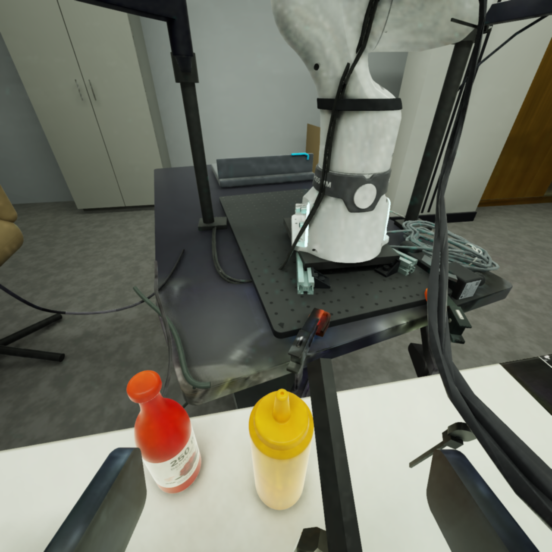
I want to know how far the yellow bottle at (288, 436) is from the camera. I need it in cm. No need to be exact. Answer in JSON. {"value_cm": 13}
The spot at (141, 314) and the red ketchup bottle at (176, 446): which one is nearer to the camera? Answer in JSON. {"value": "red ketchup bottle at (176, 446)"}
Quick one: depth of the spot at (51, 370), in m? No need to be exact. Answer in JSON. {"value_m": 1.17}
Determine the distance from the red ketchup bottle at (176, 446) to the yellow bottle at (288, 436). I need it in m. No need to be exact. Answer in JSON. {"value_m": 0.07}
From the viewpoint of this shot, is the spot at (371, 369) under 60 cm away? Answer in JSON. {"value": false}
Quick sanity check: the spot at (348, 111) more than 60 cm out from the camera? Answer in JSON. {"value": false}
